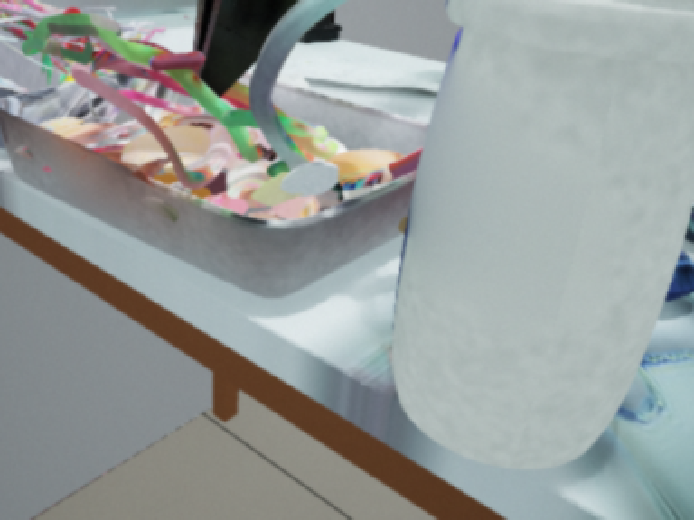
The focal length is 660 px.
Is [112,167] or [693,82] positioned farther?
[112,167]

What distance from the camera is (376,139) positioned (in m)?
0.432

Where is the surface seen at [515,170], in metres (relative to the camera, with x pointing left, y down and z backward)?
(-0.043, -0.023, -0.171)

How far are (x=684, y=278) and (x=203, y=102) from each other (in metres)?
0.235

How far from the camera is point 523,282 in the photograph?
0.180m

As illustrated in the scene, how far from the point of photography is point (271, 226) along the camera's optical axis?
262 millimetres

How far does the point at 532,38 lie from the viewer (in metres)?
0.158

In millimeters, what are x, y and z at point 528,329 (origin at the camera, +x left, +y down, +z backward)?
(-50, 19, -185)

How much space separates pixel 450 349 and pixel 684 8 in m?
0.106

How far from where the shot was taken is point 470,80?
6.97 inches

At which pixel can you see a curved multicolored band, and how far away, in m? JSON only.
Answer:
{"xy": [262, 67], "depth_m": 0.261}

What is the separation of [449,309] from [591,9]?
8.7 cm

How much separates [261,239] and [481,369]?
0.371ft

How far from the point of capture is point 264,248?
0.273m

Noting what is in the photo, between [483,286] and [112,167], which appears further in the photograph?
[112,167]

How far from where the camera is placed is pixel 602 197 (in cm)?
16.8

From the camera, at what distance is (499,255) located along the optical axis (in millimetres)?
180

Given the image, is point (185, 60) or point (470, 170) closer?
point (470, 170)

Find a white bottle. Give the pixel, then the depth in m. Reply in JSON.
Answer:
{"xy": [503, 210], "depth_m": 0.176}
